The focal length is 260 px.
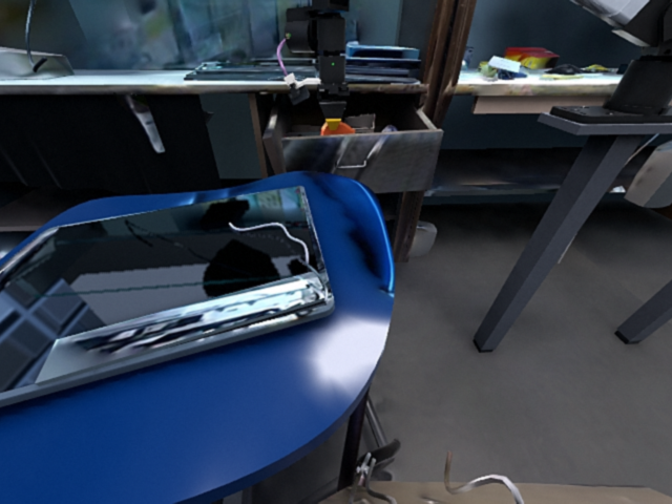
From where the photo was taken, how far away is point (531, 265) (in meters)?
0.552

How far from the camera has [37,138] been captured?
2.273 ft

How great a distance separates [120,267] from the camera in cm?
27.2

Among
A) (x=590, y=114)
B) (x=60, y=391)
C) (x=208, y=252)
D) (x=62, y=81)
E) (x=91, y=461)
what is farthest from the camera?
(x=62, y=81)

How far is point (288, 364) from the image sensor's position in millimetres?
211

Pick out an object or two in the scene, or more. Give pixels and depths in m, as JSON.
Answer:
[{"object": "flat rectangular panel", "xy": [70, 334], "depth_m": 0.209}, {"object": "red yellow cardboard box", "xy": [533, 59], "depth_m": 0.880}]

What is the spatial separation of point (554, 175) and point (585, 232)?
1.443 ft

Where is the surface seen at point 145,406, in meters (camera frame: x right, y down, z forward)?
(-0.128, 0.104, 0.177)

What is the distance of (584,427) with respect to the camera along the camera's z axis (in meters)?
0.610

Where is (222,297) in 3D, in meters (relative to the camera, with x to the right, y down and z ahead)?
(-0.099, 0.040, 0.230)

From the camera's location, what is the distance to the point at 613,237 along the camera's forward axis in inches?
47.44

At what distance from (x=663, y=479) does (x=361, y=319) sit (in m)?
0.808

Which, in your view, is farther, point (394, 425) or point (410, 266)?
point (410, 266)

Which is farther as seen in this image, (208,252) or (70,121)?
(70,121)

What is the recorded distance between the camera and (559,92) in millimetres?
703

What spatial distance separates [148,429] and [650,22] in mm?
648

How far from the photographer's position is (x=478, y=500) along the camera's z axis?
247 millimetres

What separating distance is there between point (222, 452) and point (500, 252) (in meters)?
1.221
